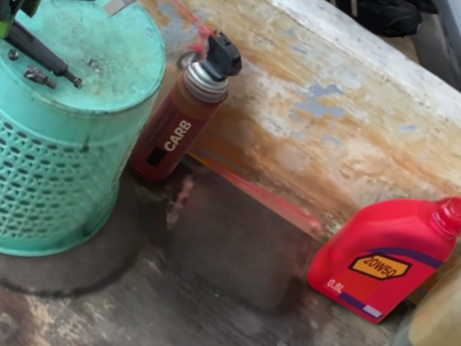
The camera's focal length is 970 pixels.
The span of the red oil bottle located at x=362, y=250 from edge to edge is 11.4 centimeters.
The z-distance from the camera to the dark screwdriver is 93.8 centimeters.
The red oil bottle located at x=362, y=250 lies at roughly 116.7 centimeters from the camera.
